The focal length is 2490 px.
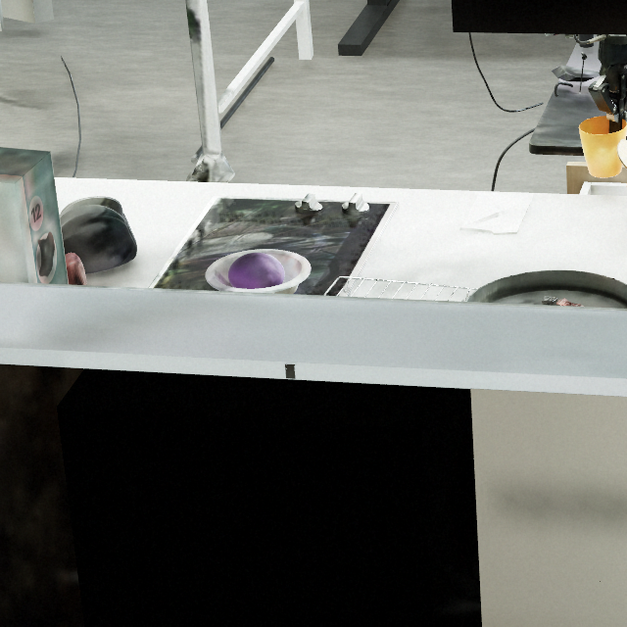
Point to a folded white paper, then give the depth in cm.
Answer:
(506, 207), 398.8 cm

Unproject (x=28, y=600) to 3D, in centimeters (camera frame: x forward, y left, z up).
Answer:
(399.7, 45.7, -46.0)

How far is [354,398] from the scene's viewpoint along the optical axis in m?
3.75

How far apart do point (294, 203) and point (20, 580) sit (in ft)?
2.46

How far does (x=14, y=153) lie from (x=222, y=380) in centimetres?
47.7

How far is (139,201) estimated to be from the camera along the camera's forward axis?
13.536 ft

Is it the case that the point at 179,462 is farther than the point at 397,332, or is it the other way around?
the point at 179,462

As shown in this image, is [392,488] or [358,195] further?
[358,195]

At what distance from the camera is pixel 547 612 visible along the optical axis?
3614 mm

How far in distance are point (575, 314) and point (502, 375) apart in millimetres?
144

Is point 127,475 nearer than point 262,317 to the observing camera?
No

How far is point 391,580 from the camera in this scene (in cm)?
377.1

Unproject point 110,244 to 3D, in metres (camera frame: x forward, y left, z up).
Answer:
(3.845, 0.314, 0.107)

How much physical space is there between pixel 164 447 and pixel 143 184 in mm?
597

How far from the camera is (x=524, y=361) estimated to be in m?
3.45

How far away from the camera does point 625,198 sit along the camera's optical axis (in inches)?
157.25

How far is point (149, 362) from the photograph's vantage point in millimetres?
3601

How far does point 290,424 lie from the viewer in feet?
12.13

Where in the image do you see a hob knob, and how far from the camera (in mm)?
(360, 208), 3996 mm
